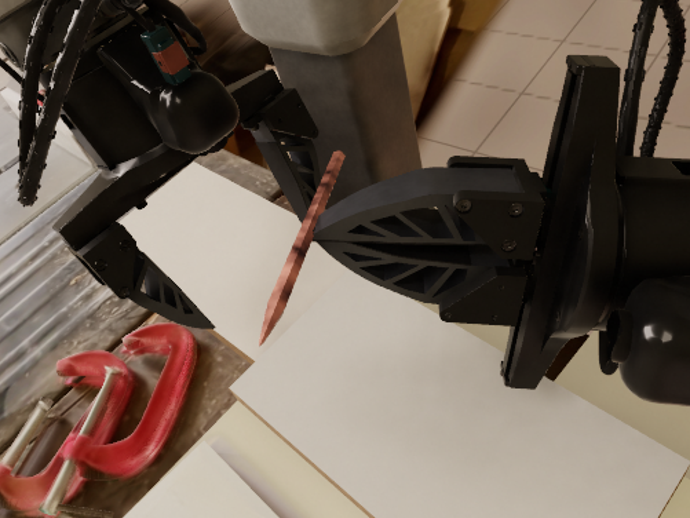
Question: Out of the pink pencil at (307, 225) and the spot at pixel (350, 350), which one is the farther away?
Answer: The spot at pixel (350, 350) is the farther one.

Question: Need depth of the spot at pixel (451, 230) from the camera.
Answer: That's 24.1 centimetres.

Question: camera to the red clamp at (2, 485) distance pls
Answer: Somewhere near 42.1 centimetres.

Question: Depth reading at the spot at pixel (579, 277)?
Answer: I'd say 22.7 centimetres.

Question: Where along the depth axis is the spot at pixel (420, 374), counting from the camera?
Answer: Close to 37.6 centimetres.

